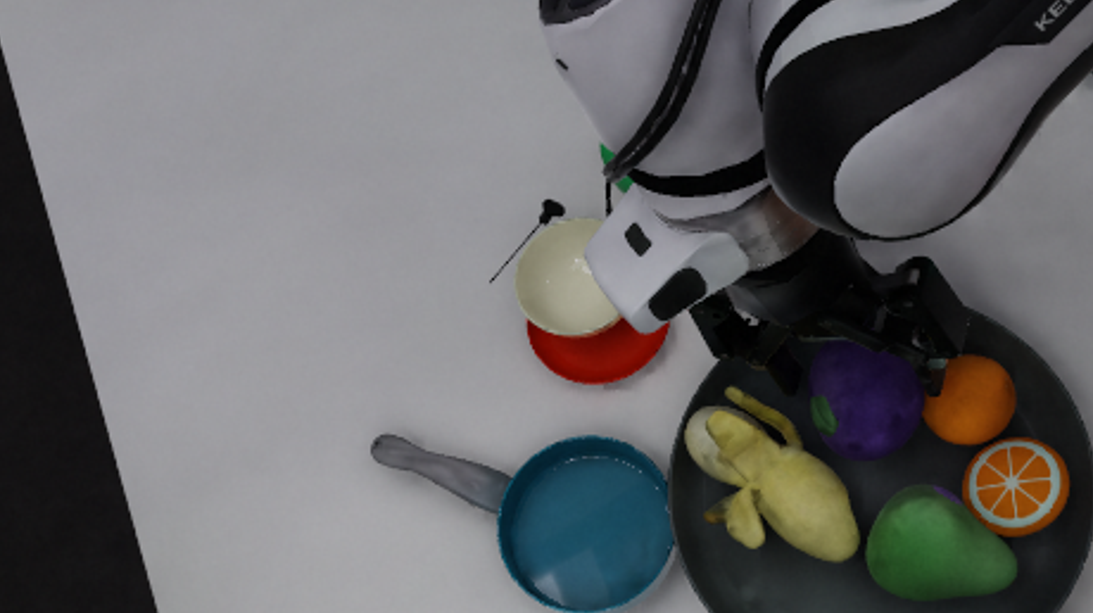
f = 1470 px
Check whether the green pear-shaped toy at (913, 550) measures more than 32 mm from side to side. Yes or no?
Yes
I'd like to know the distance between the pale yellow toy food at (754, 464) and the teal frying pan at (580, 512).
129 mm
